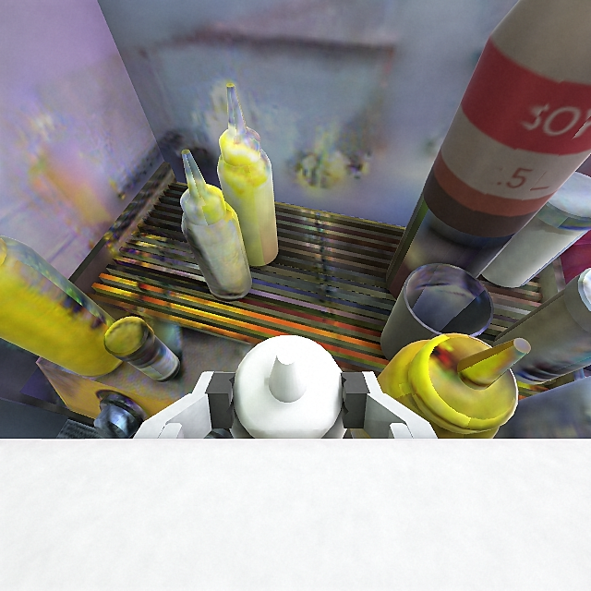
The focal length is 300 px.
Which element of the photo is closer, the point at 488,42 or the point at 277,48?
the point at 488,42

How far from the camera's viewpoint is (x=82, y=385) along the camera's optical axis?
13.42 inches

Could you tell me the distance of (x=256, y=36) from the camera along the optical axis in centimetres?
40.5

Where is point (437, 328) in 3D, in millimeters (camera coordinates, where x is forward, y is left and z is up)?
(316, -148, -34)

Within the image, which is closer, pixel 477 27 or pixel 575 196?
pixel 575 196

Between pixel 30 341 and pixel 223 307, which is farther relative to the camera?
pixel 223 307

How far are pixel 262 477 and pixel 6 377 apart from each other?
534 mm

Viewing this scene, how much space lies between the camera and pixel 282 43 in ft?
1.325

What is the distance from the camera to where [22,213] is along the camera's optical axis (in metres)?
0.394

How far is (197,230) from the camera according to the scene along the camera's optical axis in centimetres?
26.0

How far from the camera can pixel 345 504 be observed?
0.068 metres

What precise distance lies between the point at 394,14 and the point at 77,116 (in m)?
0.442

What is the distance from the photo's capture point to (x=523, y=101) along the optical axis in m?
0.161

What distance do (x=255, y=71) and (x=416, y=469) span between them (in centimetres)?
52.9

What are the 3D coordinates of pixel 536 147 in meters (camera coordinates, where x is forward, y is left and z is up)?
(0.173, -0.138, 0.085)

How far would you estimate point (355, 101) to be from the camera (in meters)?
0.437

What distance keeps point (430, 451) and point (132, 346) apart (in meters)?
0.236
